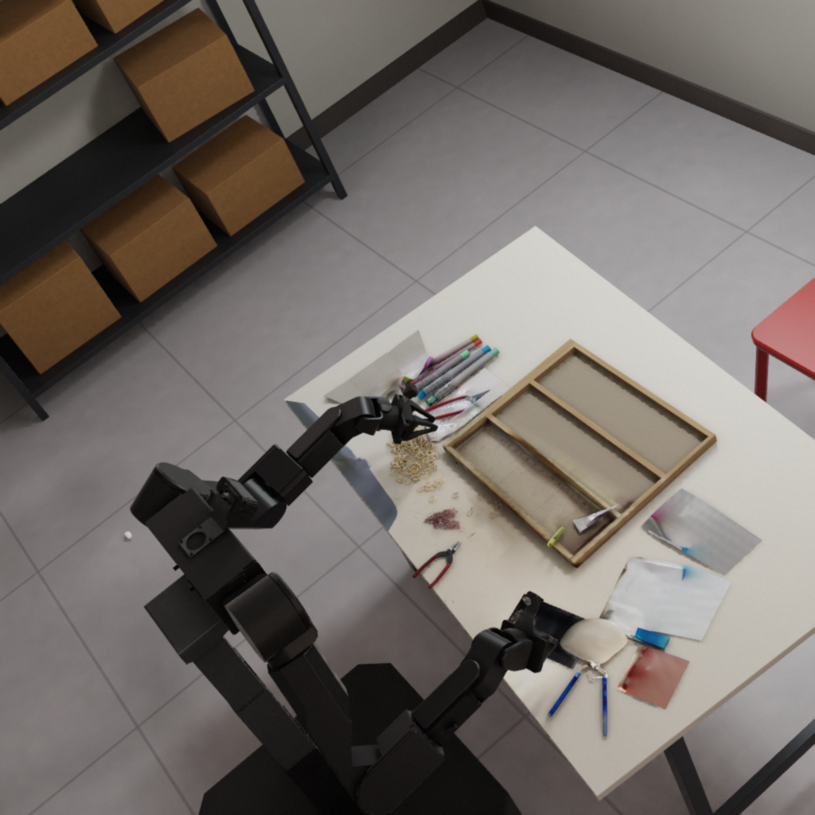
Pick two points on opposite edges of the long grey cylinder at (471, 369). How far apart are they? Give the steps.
Real size ≈ 22.0 cm
Edges: (426, 404), (498, 349)
Size in the image = √((498 − 426)² + (404 − 349)²) = 91 px
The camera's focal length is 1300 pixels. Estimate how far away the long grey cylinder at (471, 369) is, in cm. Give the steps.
Distance = focal length × real size ÷ size in the image = 1300 × 22.0 ÷ 91 = 314.3 cm
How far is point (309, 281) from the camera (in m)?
4.75
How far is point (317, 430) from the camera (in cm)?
287.7
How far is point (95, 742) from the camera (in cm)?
367.1
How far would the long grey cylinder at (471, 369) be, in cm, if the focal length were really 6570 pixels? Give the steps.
Distance = focal length × real size ÷ size in the image = 6570 × 22.0 ÷ 91 = 1588.4 cm
